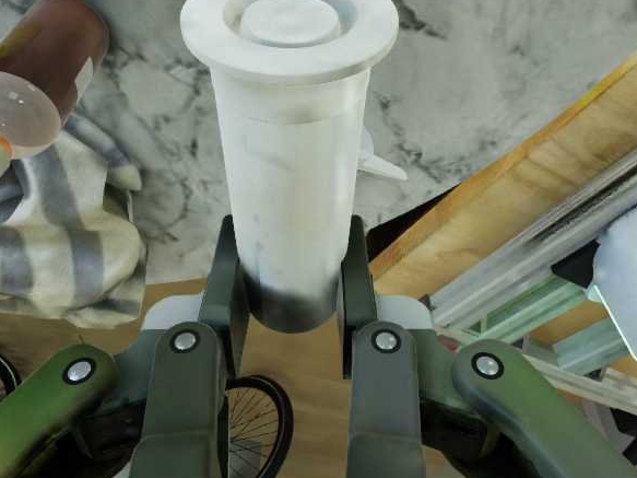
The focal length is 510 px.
closer to viewer the red capped bottle at pixel x=12, y=106 vs point x=472, y=226 ... The red capped bottle at pixel x=12, y=106.
the whitish cylindrical container at pixel x=303, y=30 z distance from camera ... 8 cm.
camera range to point x=424, y=141 ... 38 cm.
closer: point x=405, y=76 or point x=61, y=424 ... Point x=61, y=424.
camera-to-point x=221, y=36 distance ... 7 cm.
point x=393, y=366 distance from viewpoint ... 10 cm.
